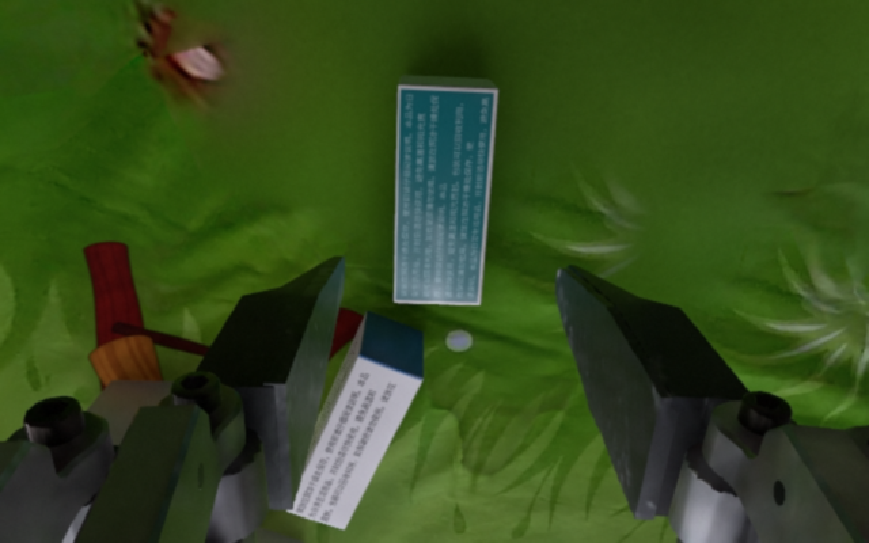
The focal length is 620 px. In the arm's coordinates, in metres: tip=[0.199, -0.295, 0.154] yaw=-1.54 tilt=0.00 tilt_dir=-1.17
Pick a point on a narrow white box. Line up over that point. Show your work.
Narrow white box: pixel (382, 391)
Spot straight below the gripper: (443, 202)
Error right in the picture: about -0.017 m
Error up in the picture: about -0.064 m
Picture right, in the arm's axes = (cos(yaw), sin(yaw)) = (cos(-1.54), sin(-1.54)) = (0.031, -1.000)
Picture up, in the arm's axes = (-sin(yaw), cos(yaw)) = (1.000, 0.031)
Move = error right * picture right + error up * picture up = -0.017 * (0.031, -1.000) + (-0.064) * (1.000, 0.031) = (-0.065, 0.015) m
Goal = tip + move = (0.199, -0.295) + (-0.065, 0.015) = (0.134, -0.280) m
Length of the move = sqrt((-0.065)^2 + 0.015^2) = 0.067 m
Lined up already (within 0.02 m)? 0.067 >= 0.02, so no
